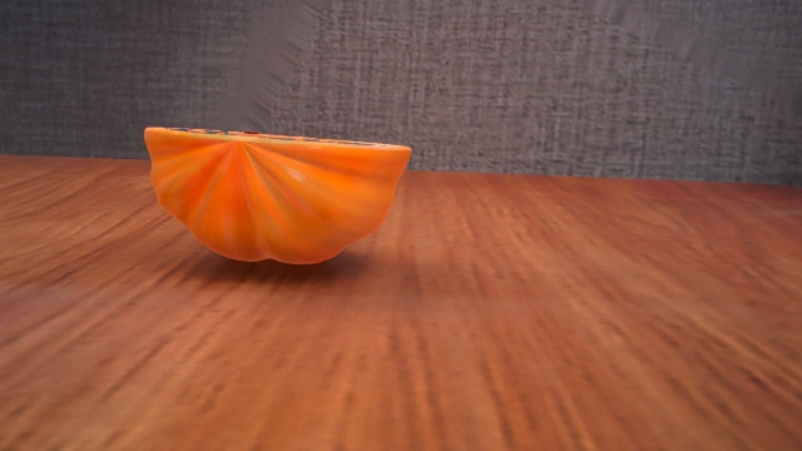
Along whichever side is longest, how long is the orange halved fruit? about 5.3 centimeters
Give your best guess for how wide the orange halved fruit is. about 2.8 centimeters
